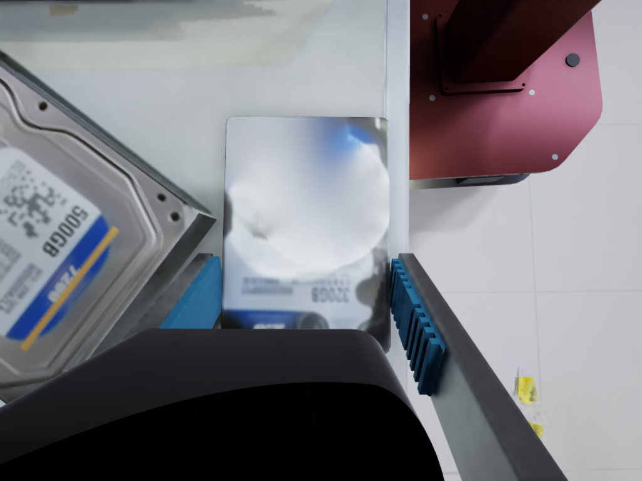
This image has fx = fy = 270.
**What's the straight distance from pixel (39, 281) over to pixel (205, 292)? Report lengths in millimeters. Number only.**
71

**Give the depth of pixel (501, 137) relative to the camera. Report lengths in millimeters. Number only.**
562

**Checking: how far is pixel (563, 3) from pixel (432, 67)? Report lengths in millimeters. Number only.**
218

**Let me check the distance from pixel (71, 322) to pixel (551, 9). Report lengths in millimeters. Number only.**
627

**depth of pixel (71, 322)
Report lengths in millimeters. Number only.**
108

